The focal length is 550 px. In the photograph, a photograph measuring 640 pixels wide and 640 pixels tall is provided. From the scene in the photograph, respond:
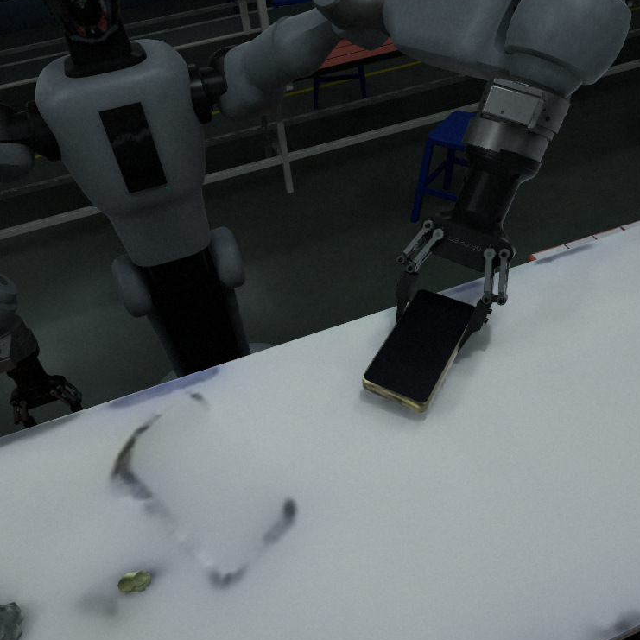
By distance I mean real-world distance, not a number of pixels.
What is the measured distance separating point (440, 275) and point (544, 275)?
186.2 cm

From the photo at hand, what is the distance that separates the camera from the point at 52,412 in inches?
84.79

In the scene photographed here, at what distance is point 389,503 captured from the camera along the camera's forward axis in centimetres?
48.1

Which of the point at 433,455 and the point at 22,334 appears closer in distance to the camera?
the point at 433,455

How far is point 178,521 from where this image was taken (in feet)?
1.60

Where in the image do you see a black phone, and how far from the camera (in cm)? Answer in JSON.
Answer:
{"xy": [417, 362], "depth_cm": 54.6}

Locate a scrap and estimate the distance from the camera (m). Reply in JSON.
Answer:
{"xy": [137, 580], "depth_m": 0.447}

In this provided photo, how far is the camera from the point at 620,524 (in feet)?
1.48

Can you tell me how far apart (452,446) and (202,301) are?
2.786 feet

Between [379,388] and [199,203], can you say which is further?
[199,203]

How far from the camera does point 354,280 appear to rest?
99.96 inches

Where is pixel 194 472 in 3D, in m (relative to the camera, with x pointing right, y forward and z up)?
(-0.119, 0.521, -0.145)

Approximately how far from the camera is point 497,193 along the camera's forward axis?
1.650 ft

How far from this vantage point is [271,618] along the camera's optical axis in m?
0.42

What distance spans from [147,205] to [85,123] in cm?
17.1

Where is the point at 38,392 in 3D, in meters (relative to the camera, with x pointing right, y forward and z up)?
(-0.492, 0.956, -0.127)

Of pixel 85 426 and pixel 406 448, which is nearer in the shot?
pixel 406 448

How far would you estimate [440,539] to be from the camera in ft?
1.49

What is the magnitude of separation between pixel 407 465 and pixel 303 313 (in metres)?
1.92
